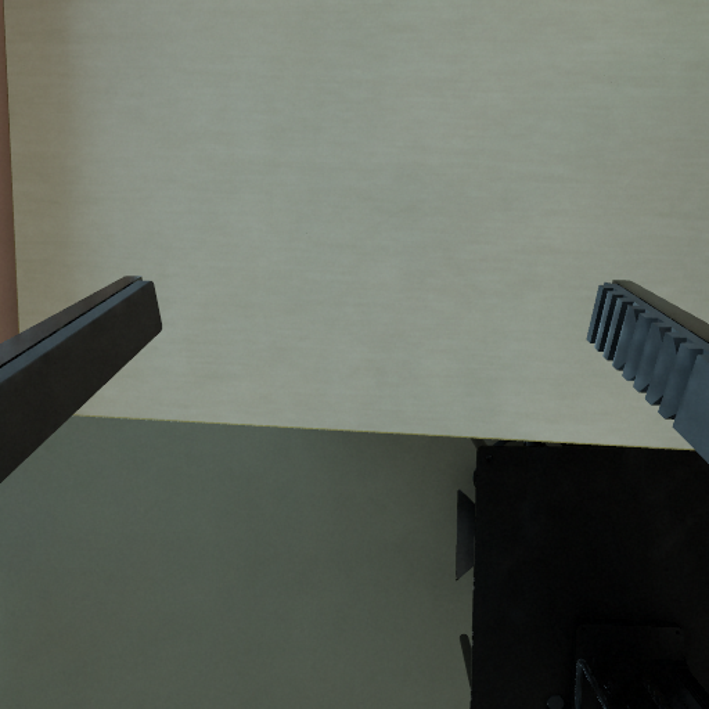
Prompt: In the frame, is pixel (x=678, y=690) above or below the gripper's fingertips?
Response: below

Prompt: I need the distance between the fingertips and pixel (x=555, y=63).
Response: 302 mm

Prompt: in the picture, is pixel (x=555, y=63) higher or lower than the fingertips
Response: higher

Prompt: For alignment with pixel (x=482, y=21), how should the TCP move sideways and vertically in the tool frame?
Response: 68 mm to the right, 97 mm up

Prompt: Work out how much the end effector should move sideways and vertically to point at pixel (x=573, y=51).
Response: 127 mm to the right, 79 mm up

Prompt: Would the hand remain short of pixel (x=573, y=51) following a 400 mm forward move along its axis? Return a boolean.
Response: false

